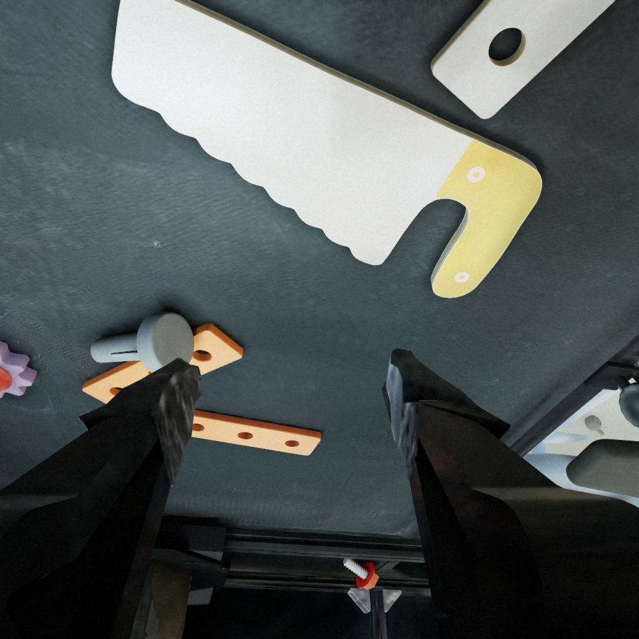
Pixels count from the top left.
the bolt seen at column 364, row 580 depth from viewpoint - 618 mm
the saw seen at column 267, row 118 depth value - 171 mm
point-to-point distance the off-white strip seen at column 480, row 77–the bolt seen at column 364, row 580 - 618 mm
extra camera distance the orange strip seen at column 268, row 439 compared to the surface at column 462, row 112 - 181 mm
